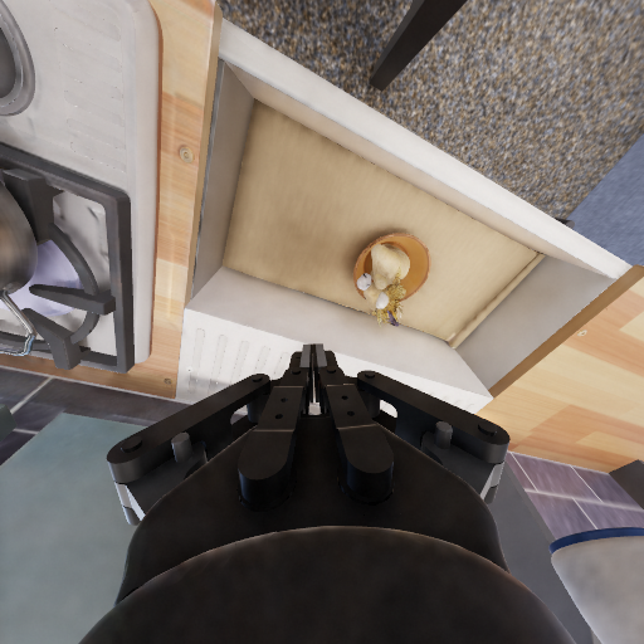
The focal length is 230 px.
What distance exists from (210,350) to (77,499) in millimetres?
112

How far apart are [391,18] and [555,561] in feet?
2.502

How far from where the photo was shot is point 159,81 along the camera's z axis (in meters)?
0.107

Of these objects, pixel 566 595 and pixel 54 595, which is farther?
pixel 566 595

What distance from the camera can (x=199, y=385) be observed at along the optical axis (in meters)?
0.224

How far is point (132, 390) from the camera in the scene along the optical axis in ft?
0.734

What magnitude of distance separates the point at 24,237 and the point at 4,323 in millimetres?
111

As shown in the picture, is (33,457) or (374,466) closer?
(374,466)

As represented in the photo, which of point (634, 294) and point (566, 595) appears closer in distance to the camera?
point (566, 595)

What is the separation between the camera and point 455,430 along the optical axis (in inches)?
3.02

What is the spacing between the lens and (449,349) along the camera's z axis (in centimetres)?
31.9

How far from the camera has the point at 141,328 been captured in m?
0.174

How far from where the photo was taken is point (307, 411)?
0.377 feet

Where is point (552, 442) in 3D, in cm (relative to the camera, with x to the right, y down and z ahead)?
(31.5, 16.4, 31.4)

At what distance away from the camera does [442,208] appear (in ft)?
0.749

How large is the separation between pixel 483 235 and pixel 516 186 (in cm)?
57.1

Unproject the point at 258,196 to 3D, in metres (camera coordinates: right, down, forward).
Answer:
(-0.060, -0.118, 0.216)

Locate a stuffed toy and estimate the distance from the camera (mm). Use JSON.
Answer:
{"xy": [377, 294], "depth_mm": 232}
